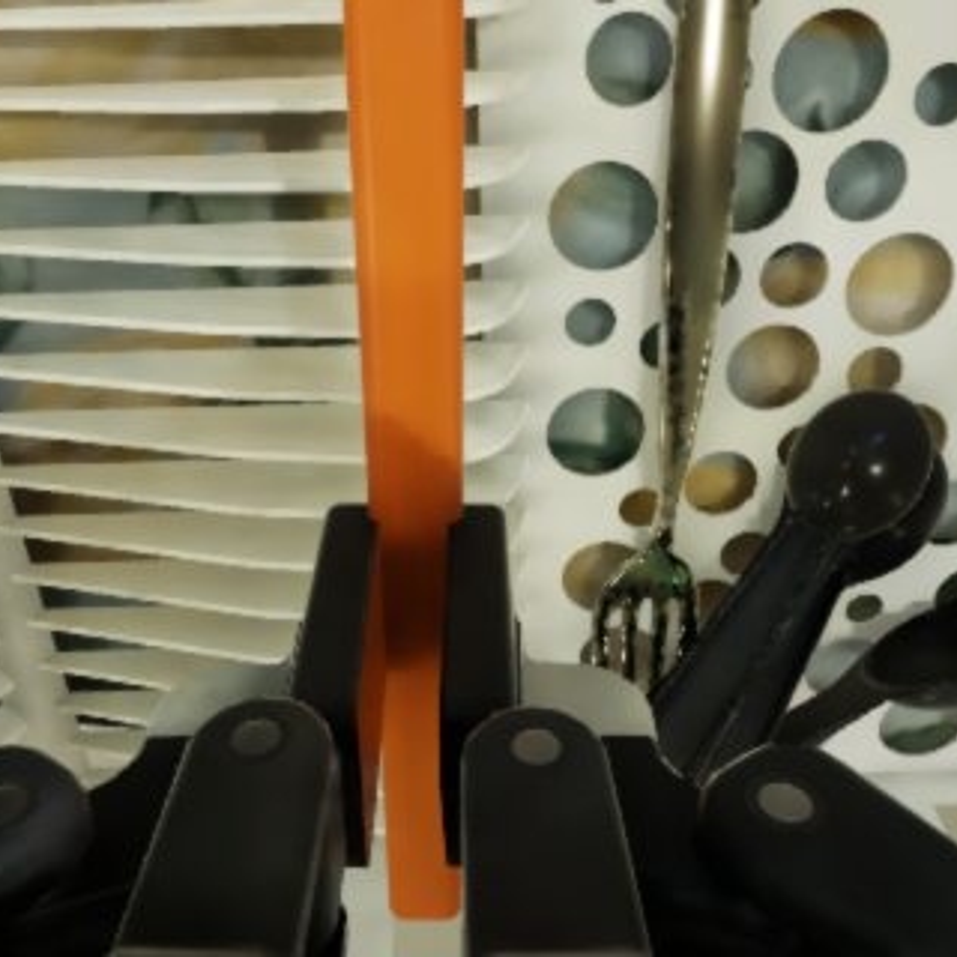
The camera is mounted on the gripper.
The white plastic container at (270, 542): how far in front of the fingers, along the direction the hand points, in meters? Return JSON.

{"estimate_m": 0.104}

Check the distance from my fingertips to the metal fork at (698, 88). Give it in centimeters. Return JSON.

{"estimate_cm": 13.1}

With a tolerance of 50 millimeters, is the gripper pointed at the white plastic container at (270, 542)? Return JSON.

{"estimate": false}

